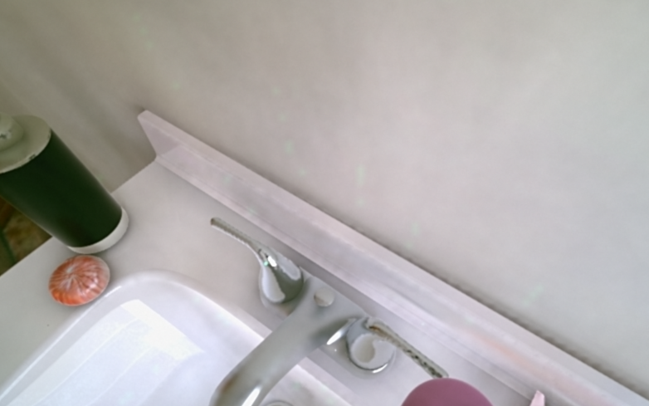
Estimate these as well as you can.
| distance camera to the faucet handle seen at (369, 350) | 27.8 cm |
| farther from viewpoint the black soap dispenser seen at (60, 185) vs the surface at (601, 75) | The black soap dispenser seen at (60, 185) |
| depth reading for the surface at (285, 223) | 37.9 cm |
